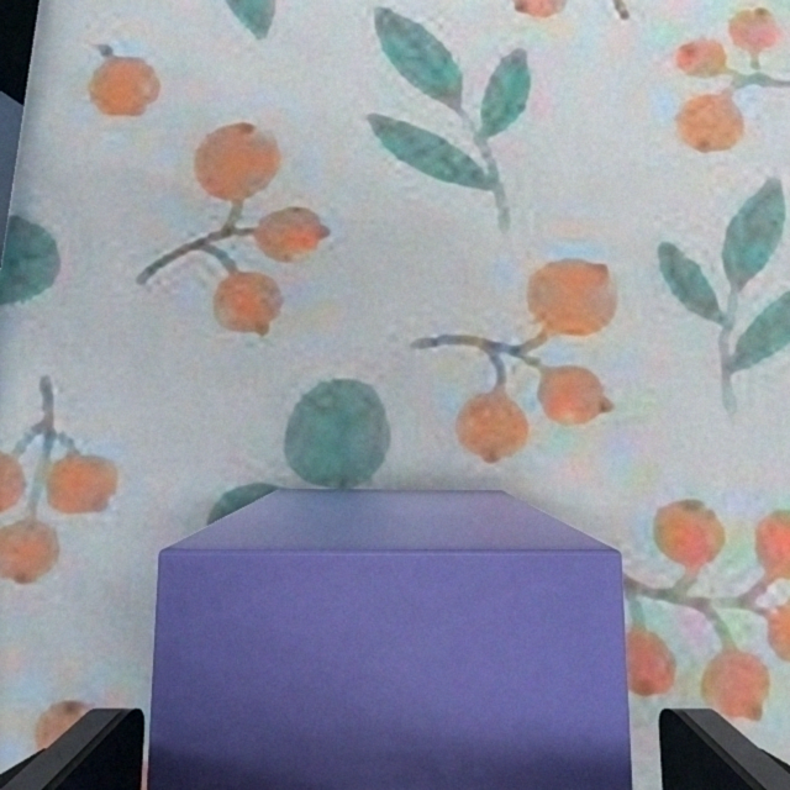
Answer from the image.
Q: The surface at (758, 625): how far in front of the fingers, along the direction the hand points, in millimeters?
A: 56 mm
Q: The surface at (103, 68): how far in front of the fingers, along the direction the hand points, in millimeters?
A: 55 mm
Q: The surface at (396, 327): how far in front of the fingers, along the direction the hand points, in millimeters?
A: 55 mm
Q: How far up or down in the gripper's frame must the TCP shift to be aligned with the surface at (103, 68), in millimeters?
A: up 182 mm
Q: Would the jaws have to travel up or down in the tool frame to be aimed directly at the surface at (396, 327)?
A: up
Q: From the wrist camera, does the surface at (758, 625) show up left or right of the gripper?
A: right
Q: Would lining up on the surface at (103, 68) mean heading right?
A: no
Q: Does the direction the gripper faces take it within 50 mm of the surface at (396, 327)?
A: no
